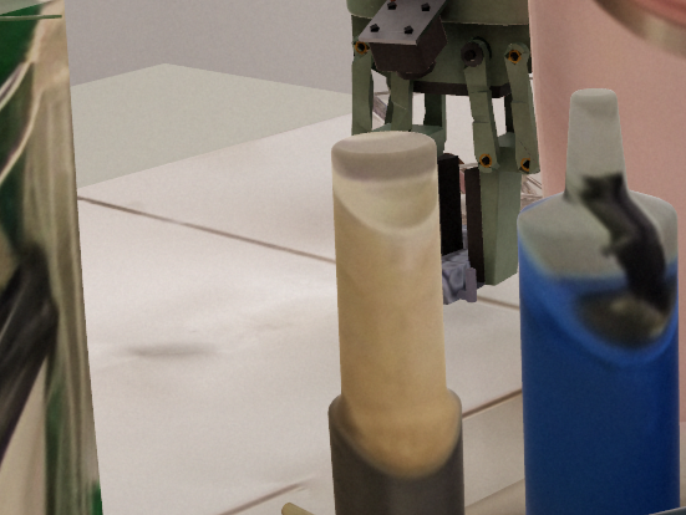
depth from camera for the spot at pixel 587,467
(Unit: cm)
71.8 centimeters
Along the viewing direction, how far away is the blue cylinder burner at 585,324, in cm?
70.5 centimeters
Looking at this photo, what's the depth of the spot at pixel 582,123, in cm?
70.5 centimeters
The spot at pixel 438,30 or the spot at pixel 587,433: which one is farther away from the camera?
The spot at pixel 438,30
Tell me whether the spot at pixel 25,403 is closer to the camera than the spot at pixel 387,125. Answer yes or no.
Yes
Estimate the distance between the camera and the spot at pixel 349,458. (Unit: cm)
65.2 centimeters
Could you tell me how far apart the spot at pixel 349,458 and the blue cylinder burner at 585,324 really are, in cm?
9.6 centimeters
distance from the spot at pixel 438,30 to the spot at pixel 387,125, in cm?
8.5 centimeters
